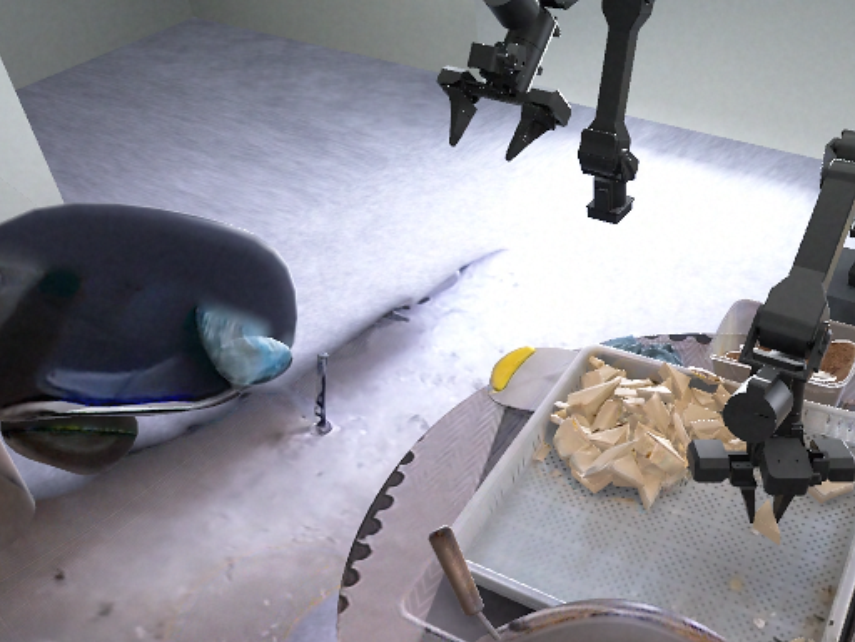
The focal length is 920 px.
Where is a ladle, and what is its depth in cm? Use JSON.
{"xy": [458, 569], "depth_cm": 95.2}
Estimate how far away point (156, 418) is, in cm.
245.6
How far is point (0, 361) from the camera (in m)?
1.796
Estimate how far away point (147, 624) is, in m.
1.944
